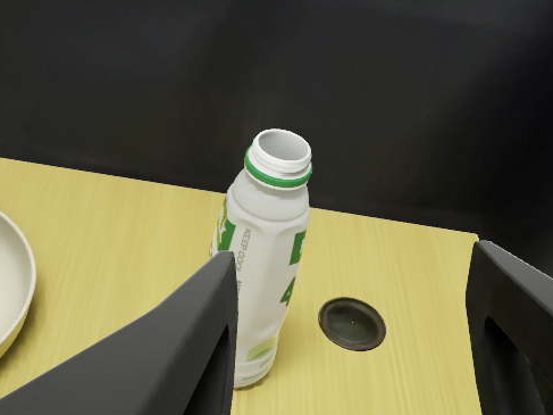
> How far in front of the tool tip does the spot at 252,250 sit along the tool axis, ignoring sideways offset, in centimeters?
Estimated 24.5 cm.
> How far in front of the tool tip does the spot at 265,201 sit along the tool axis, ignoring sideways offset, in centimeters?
Estimated 24.8 cm.
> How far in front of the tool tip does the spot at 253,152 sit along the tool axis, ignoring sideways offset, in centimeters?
Estimated 26.1 cm.
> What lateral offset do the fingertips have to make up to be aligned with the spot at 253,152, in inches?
Around 1.6 in to the left.
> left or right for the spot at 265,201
The spot at 265,201? left.
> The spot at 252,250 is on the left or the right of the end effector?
Confirmed: left.
